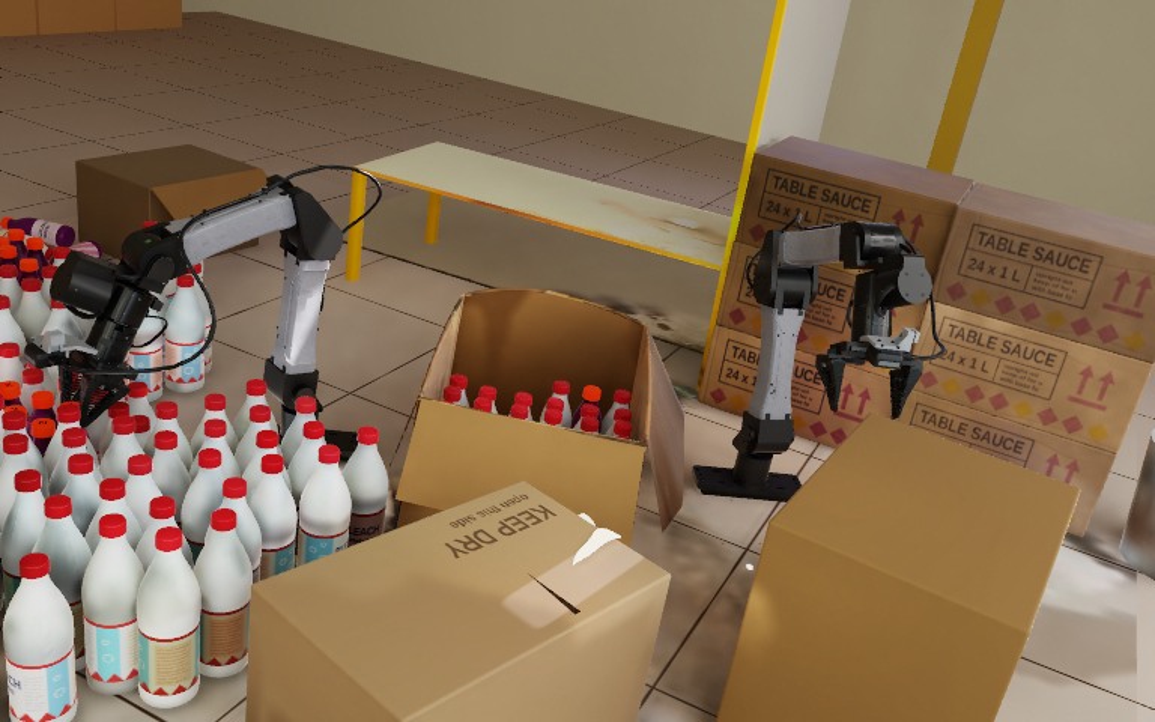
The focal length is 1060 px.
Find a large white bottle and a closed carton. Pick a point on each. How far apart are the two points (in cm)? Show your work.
Large white bottle: pixel (158, 590), depth ≈ 118.1 cm
Closed carton: pixel (921, 617), depth ≈ 114.0 cm
Difference across the image ≈ 83.4 cm
Depth difference = 118.1 - 114.0 = 4.1 cm
Straight-line distance = √(difference across the image² + depth difference²) = √(83.4² + 4.1²) = 83.5 cm
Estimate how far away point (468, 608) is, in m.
1.106
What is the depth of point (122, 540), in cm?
119.4
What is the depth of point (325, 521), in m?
1.421
